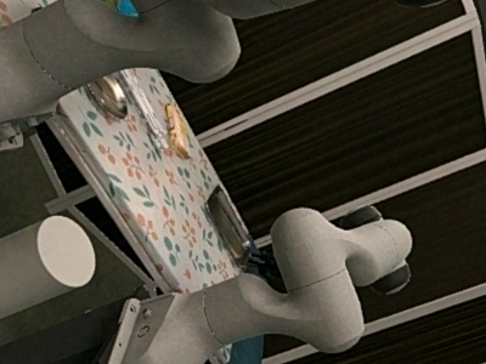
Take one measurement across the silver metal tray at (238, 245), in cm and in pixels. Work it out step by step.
Real size ≈ 26.4 cm
Edges: (210, 194), (247, 262)
Apparent size = √((247 - 210)² + (262 - 194)²) = 77 px
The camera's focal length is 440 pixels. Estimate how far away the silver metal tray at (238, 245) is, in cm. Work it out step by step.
Distance = focal length · real size / apparent size = 440 · 26.4 / 77 = 150.9 cm
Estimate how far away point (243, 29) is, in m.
1.569
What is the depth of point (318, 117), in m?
1.643
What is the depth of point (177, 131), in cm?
130.6
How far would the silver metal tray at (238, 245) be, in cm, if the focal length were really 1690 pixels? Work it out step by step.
Distance = focal length · real size / apparent size = 1690 · 26.4 / 77 = 579.4 cm
